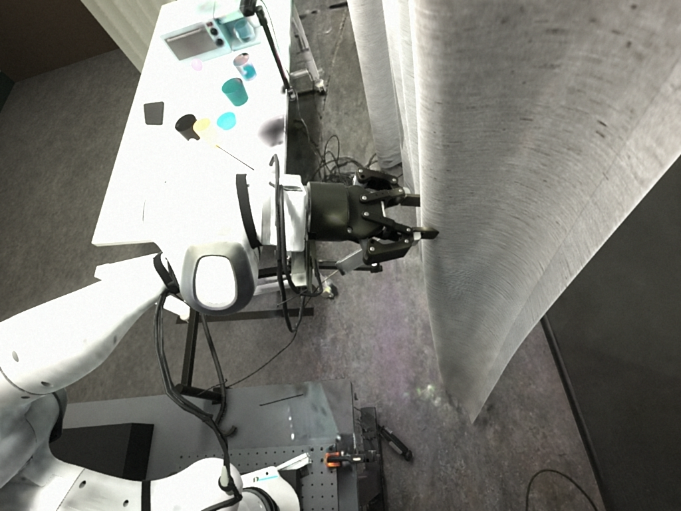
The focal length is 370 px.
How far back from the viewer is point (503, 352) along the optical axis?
645mm

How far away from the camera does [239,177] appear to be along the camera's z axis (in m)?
0.431

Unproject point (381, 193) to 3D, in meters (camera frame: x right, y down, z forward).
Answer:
(0.053, -0.080, 0.487)

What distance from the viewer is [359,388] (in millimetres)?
1885

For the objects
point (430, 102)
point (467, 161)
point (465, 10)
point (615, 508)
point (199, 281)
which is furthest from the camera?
point (615, 508)

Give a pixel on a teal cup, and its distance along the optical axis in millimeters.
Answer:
(235, 96), 1854 millimeters

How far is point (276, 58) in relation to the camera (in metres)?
1.737

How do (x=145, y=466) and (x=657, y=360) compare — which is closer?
(x=145, y=466)

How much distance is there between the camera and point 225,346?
85.60 inches

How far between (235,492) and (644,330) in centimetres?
193.3

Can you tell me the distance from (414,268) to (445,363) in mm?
945

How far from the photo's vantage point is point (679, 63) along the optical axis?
0.198 metres

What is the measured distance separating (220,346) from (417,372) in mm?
1134

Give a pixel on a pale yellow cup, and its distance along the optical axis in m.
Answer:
(208, 129), 1.722 m

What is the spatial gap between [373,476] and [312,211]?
4.696ft

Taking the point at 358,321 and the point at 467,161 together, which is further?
the point at 358,321

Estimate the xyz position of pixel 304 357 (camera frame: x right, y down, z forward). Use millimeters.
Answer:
(-194, 555, 2027)

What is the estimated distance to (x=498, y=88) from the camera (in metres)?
0.284

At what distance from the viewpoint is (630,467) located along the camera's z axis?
1495 millimetres
